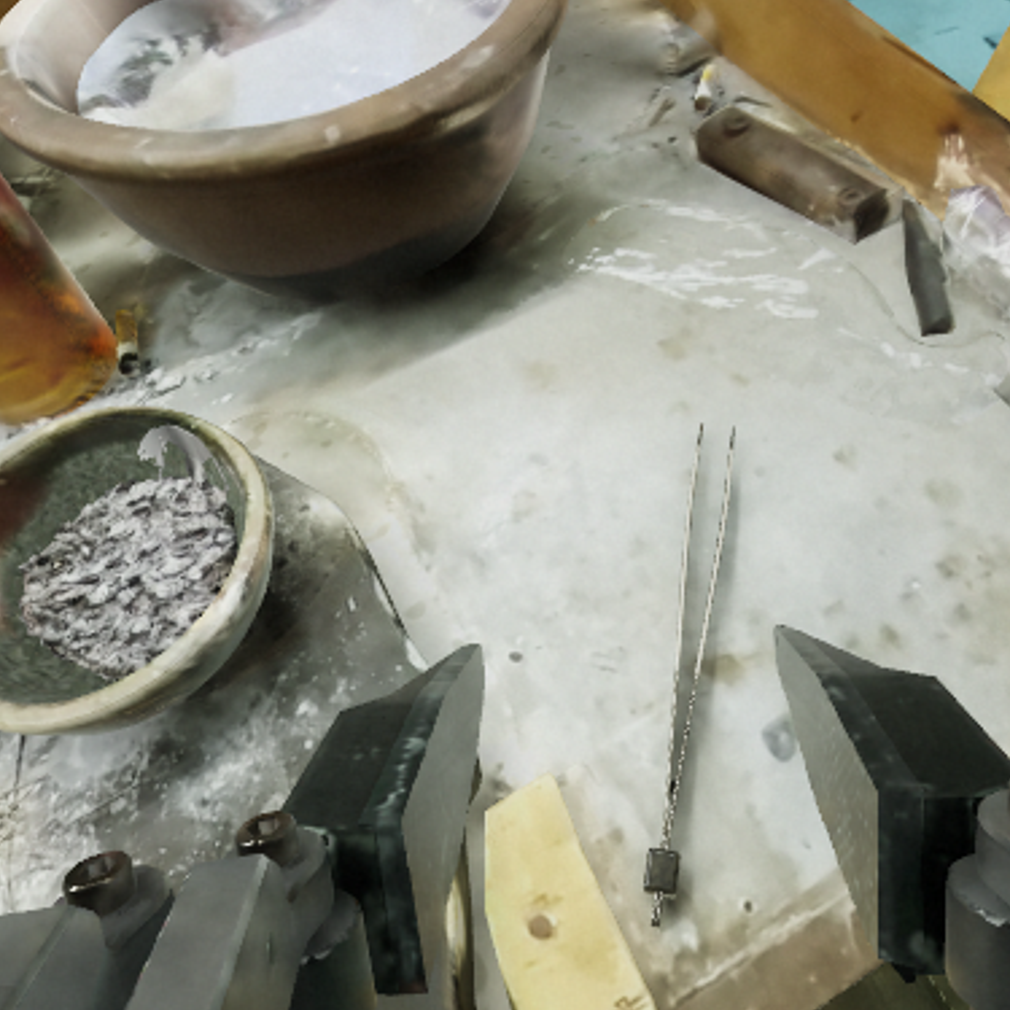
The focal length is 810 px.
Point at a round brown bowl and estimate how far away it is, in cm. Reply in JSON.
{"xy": [316, 52], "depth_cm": 35.5}
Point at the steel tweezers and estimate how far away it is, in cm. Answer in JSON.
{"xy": [661, 857], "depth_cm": 22.3}
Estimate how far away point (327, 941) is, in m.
0.071
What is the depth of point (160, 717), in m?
0.237
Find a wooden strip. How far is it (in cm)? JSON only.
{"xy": [553, 954], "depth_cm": 21.6}
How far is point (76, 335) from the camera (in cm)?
33.9
